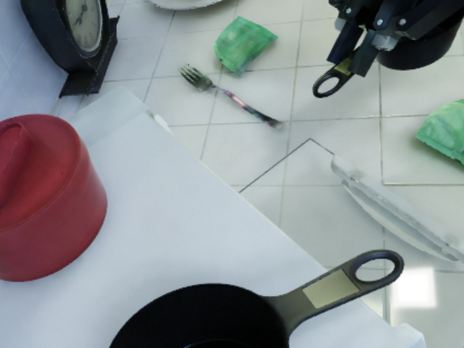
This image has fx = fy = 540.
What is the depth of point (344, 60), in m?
0.48
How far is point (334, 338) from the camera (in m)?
0.32
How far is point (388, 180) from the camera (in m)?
0.62
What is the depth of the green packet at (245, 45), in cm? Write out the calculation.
Real size ≈ 6.5 cm
Endpoints: (225, 27), (257, 56)
Size in the image = sqrt((257 - 225)^2 + (56 - 27)^2) = 43 px
Depth = focal length * real size / size in the image = 540 * 6.5 / 43 = 81.6 cm
